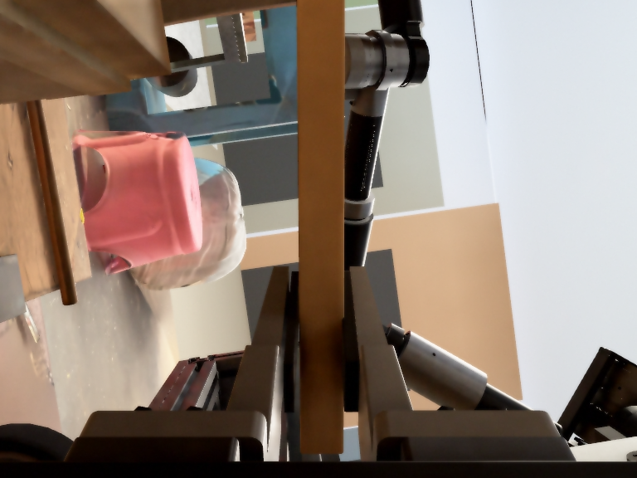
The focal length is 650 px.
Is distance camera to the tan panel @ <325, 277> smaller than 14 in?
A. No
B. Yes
B.
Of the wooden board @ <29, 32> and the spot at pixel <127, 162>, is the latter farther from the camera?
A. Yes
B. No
A.
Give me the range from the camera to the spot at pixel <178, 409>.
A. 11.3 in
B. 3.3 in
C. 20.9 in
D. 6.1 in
C.
